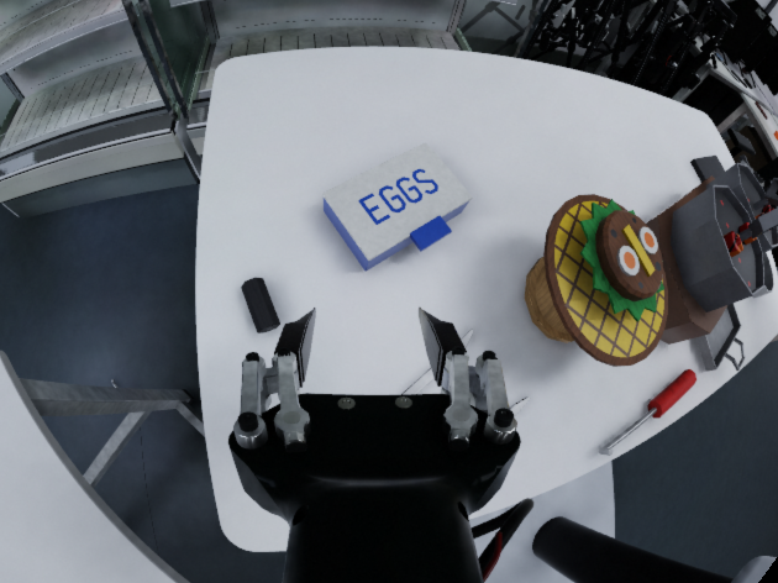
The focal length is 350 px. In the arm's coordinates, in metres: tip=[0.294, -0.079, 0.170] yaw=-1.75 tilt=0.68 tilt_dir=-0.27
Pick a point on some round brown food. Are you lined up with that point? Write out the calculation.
Round brown food: pixel (623, 274)
Going straight down, the gripper lands at: (355, 336)
Gap right in the image ≈ 0.191 m
Gap up in the image ≈ 0.020 m
Image right, in the arm's axes = (cos(yaw), sin(yaw)) = (cos(-1.75), sin(-1.75)) = (-0.178, -0.984)
Image up, in the arm's axes = (-sin(yaw), cos(yaw)) = (0.984, -0.178)
Move = gap right × image right + gap up × image up = 0.191 × (-0.178, -0.984) + 0.020 × (0.984, -0.178) = (-0.014, -0.192) m
New position = tip + move = (0.294, -0.079) + (-0.014, -0.192) = (0.280, -0.271) m
Length of the move = √((-0.014)² + (-0.192)²) = 0.193 m
Lined up (within 0.02 m)? 0.193 ≥ 0.02, so no
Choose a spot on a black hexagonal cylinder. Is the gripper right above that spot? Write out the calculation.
Black hexagonal cylinder: pixel (266, 314)
Going straight down, the gripper lands at: (355, 336)
Gap right in the image ≈ -0.078 m
Gap up in the image ≈ 0.013 m
Image right, in the arm's axes = (cos(yaw), sin(yaw)) = (cos(-1.75), sin(-1.75)) = (-0.178, -0.984)
Image up, in the arm's axes = (-sin(yaw), cos(yaw)) = (0.984, -0.178)
Move = gap right × image right + gap up × image up = -0.078 × (-0.178, -0.984) + 0.013 × (0.984, -0.178) = (0.027, 0.074) m
New position = tip + move = (0.294, -0.079) + (0.027, 0.074) = (0.321, -0.005) m
Length of the move = √(0.027² + 0.074²) = 0.079 m
Lined up (within 0.02 m)? 0.079 ≥ 0.02, so no
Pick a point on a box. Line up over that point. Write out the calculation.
Box: pixel (399, 187)
Going straight down, the gripper lands at: (355, 336)
Gap right in the image ≈ 0.039 m
Gap up in the image ≈ 0.134 m
Image right, in the arm's axes = (cos(yaw), sin(yaw)) = (cos(-1.75), sin(-1.75)) = (-0.178, -0.984)
Image up, in the arm's axes = (-sin(yaw), cos(yaw)) = (0.984, -0.178)
Move = gap right × image right + gap up × image up = 0.039 × (-0.178, -0.984) + 0.134 × (0.984, -0.178) = (0.125, -0.062) m
New position = tip + move = (0.294, -0.079) + (0.125, -0.062) = (0.419, -0.141) m
Length of the move = √(0.125² + (-0.062)²) = 0.140 m
Lined up before the move (within 0.02 m)? 0.140 ≥ 0.02, so no
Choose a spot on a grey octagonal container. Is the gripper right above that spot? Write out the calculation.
Grey octagonal container: pixel (744, 269)
Going straight down, the gripper lands at: (355, 336)
Gap right in the image ≈ 0.436 m
Gap up in the image ≈ 0.029 m
Image right, in the arm's axes = (cos(yaw), sin(yaw)) = (cos(-1.75), sin(-1.75)) = (-0.178, -0.984)
Image up, in the arm's axes = (-sin(yaw), cos(yaw)) = (0.984, -0.178)
Move = gap right × image right + gap up × image up = 0.436 × (-0.178, -0.984) + 0.029 × (0.984, -0.178) = (-0.049, -0.434) m
New position = tip + move = (0.294, -0.079) + (-0.049, -0.434) = (0.245, -0.513) m
Length of the move = √((-0.049)² + (-0.434)²) = 0.437 m
Lined up (within 0.02 m)? 0.437 ≥ 0.02, so no
